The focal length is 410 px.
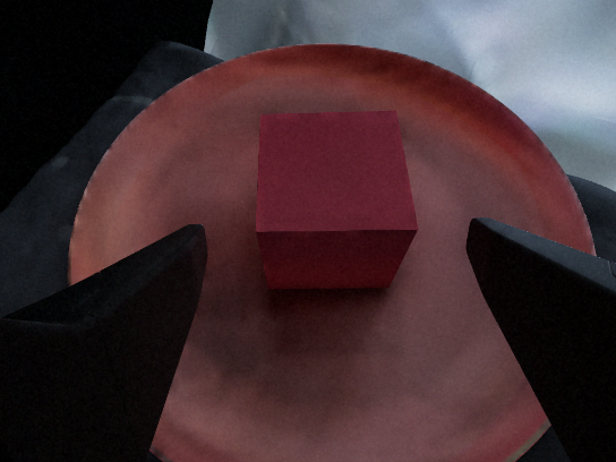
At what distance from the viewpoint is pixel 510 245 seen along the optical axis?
92mm

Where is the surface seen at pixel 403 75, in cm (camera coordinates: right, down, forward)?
(4.8, -7.9, 20.6)

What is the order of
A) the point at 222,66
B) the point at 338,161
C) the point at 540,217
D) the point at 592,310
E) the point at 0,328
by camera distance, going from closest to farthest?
the point at 0,328, the point at 592,310, the point at 338,161, the point at 540,217, the point at 222,66

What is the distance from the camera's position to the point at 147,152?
18.8 cm

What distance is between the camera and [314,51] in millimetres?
206

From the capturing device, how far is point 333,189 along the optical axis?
13.1 centimetres

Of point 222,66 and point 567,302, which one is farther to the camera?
point 222,66

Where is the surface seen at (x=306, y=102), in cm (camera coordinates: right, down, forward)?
(-0.1, -6.9, 21.5)

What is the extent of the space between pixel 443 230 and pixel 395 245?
58 mm

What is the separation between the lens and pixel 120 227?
0.173 m

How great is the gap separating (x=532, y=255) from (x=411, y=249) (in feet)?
0.305

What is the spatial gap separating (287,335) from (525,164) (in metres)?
0.127

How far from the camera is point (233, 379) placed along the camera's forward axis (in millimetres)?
152

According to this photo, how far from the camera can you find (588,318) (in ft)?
0.238

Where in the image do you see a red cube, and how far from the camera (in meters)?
[317,215], 0.127 meters

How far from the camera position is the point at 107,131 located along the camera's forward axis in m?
0.212

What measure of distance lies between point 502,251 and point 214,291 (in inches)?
4.45

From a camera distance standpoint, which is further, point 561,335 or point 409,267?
point 409,267
